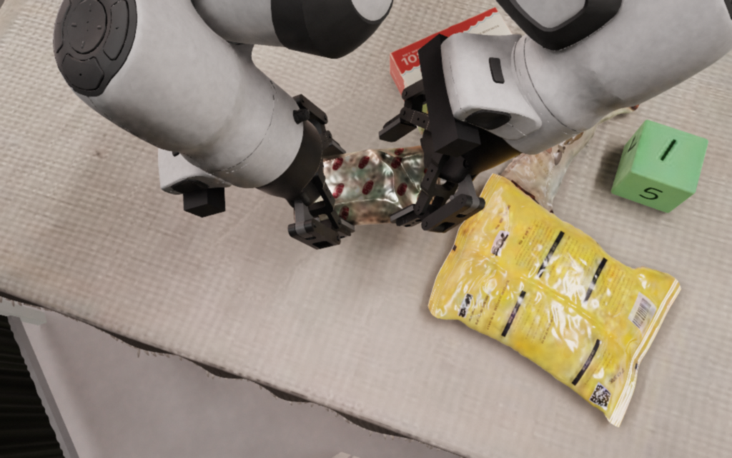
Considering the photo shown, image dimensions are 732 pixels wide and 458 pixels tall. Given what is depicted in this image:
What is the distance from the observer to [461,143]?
45.0 centimetres

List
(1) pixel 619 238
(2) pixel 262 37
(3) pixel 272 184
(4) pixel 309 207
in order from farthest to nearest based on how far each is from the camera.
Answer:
(1) pixel 619 238 > (4) pixel 309 207 > (3) pixel 272 184 > (2) pixel 262 37

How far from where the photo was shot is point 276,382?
687mm

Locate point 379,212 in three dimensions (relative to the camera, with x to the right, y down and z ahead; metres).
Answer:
(0.013, -0.017, 0.612)

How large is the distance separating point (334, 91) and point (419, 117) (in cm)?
25.5

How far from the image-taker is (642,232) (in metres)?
0.713

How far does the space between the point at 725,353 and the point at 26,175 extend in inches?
34.38

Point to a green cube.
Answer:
[655,154]

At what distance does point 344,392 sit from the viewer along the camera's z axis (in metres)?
0.679

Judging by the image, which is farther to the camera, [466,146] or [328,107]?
[328,107]

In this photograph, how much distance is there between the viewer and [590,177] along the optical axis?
73.6 centimetres

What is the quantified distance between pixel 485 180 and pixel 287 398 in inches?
14.82

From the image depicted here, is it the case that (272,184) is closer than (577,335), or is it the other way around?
(272,184)

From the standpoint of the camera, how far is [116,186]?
771 millimetres

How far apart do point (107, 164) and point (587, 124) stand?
600 millimetres

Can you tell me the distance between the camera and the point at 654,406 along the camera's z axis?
656 millimetres

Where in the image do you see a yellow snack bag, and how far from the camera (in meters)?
(574, 283), 0.649 meters

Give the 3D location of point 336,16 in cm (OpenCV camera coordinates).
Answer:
(-1.7, -12.5, 35.5)

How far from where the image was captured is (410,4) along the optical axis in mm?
825
